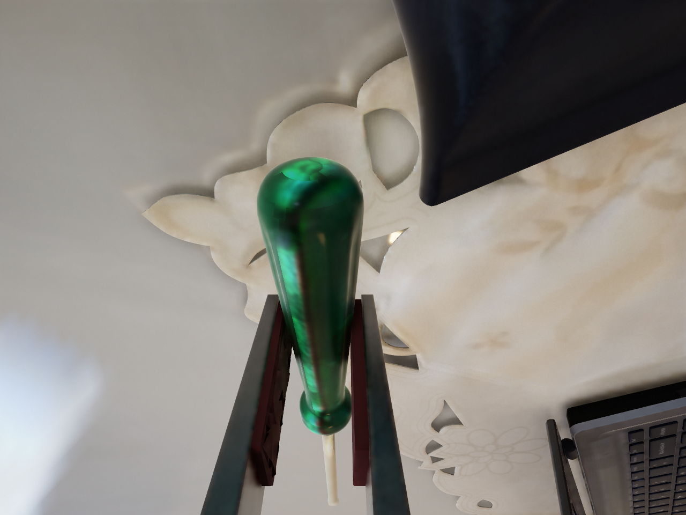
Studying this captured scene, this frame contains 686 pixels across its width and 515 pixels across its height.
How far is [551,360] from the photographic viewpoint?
0.212 metres

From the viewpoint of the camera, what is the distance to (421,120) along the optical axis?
0.080 meters

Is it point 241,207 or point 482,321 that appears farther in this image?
point 482,321

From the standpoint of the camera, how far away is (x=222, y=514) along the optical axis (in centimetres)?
6.4

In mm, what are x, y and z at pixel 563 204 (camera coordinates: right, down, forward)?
(86, -21, 140)

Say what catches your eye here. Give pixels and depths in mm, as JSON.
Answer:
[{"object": "green handled screwdriver", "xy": [313, 286], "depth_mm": 80}]

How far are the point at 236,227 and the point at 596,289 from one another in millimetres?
172

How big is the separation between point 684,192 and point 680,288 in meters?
0.062

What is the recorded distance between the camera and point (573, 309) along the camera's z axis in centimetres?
18.3

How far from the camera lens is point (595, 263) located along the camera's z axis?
6.44 inches

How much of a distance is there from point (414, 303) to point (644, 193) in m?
0.103

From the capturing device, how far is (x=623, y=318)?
18.8 cm

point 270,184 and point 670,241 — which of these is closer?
point 270,184

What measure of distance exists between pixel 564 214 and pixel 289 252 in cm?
12.4

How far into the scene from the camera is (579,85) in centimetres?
6.6

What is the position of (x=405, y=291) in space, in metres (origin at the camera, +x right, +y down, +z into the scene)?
(0.030, 0.016, 0.173)

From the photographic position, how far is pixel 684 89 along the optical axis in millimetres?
70
